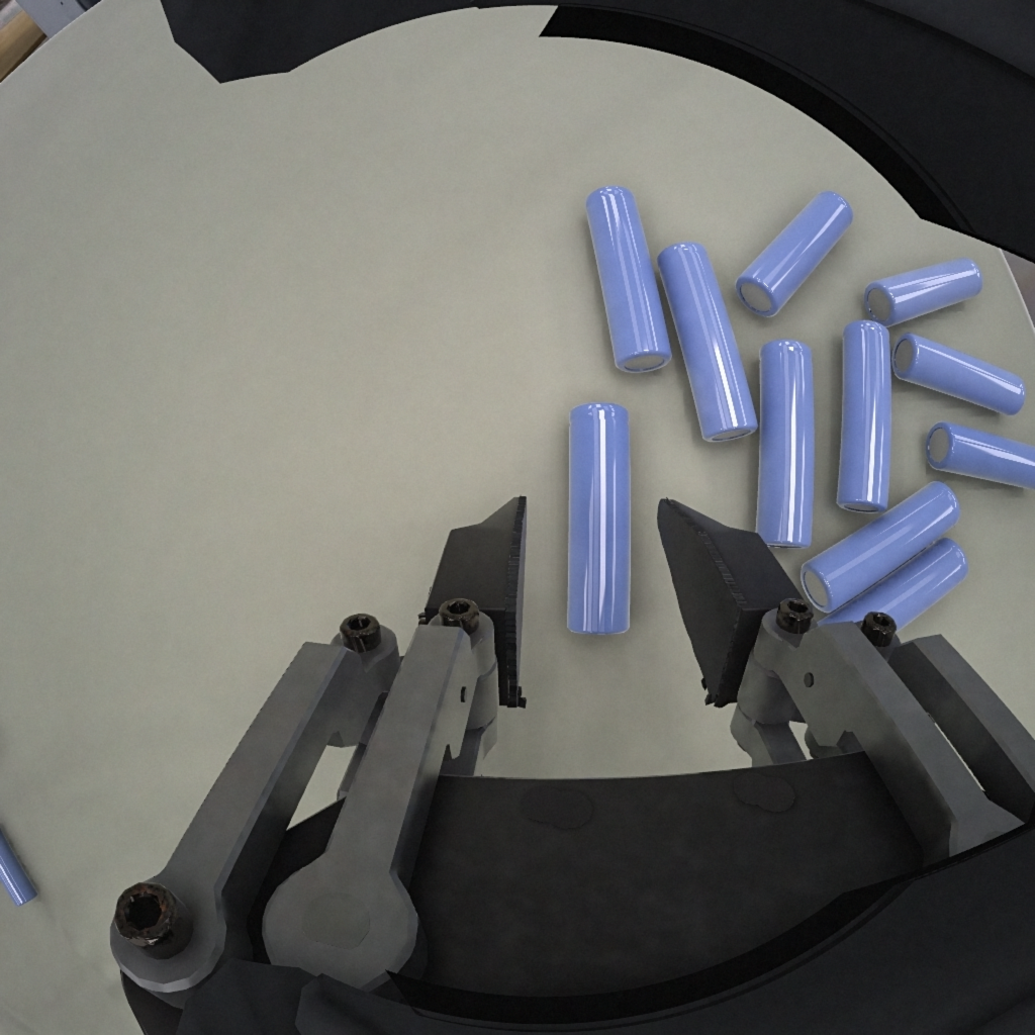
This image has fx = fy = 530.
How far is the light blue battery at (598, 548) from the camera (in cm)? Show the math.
Actual size ≈ 6.5 cm
Opposite edges: (598, 634), (600, 402)
Size in the image = √((600 - 598)² + (634 - 402)²) = 232 px
Distance = focal length × actual size / size in the image = 530 × 6.5 / 232 = 14.8 cm
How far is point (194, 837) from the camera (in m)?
0.03
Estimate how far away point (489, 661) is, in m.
0.07
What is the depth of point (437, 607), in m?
0.08
